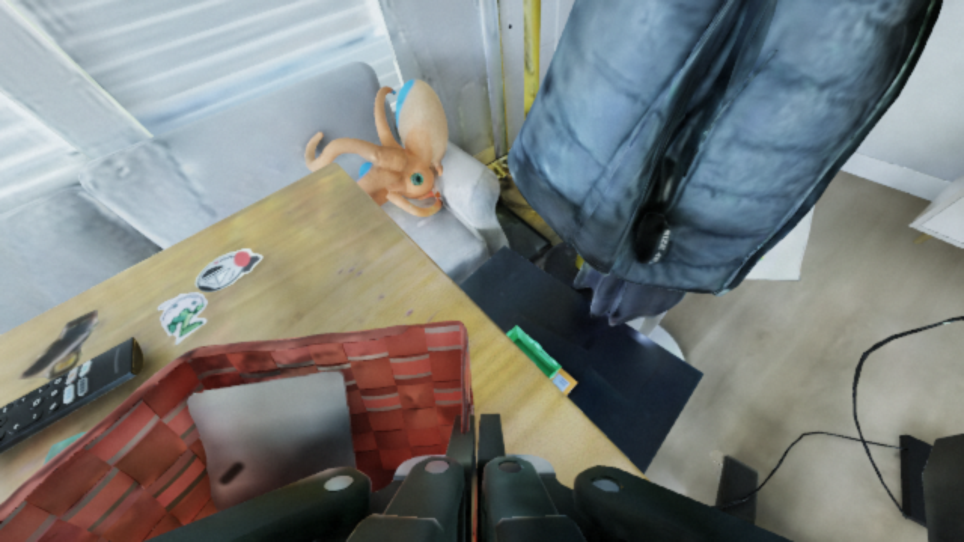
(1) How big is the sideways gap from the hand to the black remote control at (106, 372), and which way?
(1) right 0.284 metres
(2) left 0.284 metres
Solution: (2) left 0.284 metres
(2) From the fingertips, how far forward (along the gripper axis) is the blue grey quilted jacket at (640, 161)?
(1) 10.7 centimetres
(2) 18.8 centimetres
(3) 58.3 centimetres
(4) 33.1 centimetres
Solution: (2) 18.8 centimetres
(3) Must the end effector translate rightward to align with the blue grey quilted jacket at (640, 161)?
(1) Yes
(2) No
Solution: (1) Yes
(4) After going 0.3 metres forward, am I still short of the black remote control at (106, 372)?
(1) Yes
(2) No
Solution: (2) No
